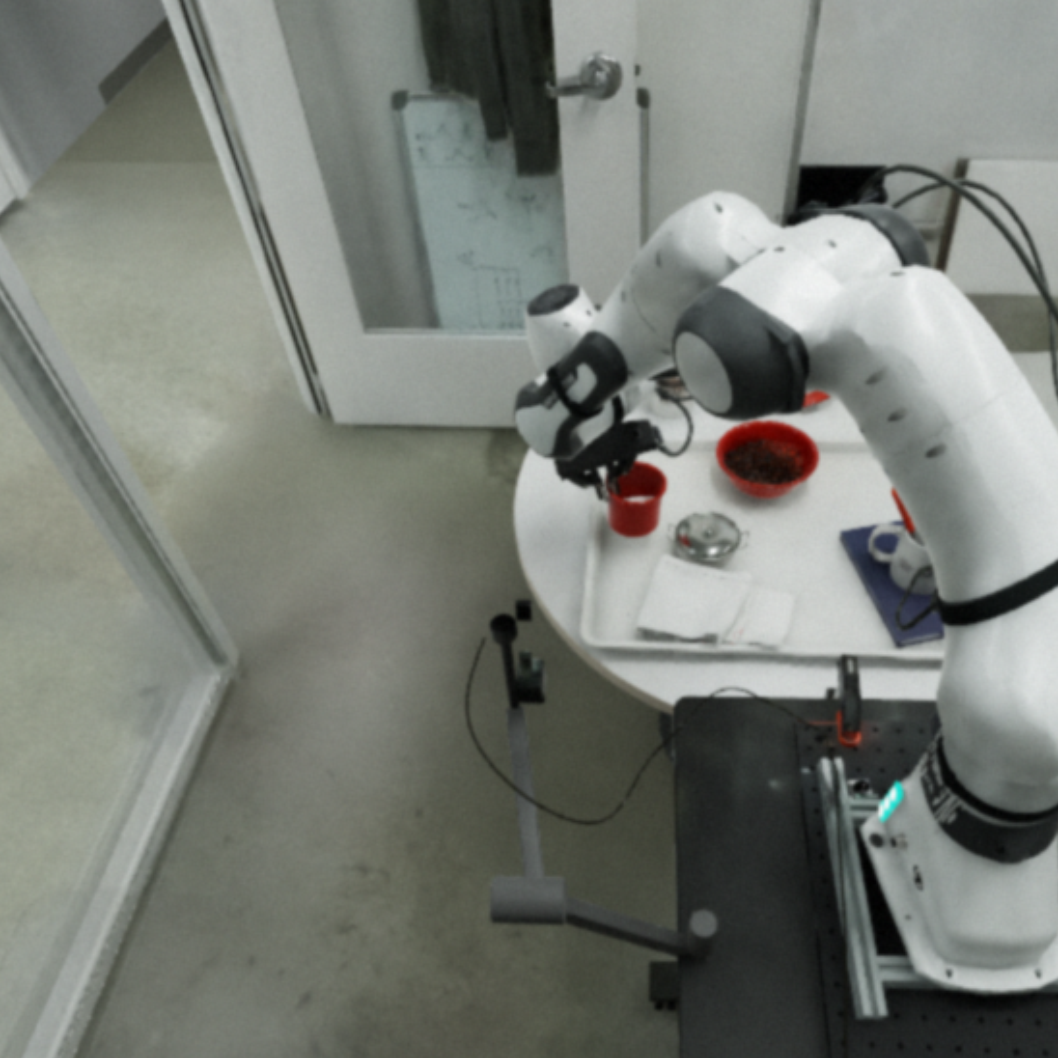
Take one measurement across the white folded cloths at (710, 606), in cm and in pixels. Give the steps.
Actual size ≈ 21.0 cm
Endpoints: (647, 592), (789, 624)
Apparent size = √((789 − 647)² + (624 − 592)²) = 146 px
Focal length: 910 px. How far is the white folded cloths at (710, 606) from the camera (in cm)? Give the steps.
Depth = focal length × actual size / apparent size = 910 × 21.0 / 146 = 130.9 cm
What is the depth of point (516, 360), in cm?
254.1
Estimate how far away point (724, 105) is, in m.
2.10
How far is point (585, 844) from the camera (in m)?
1.90
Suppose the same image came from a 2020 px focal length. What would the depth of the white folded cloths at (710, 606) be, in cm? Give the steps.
Depth = focal length × actual size / apparent size = 2020 × 21.0 / 146 = 290.5 cm
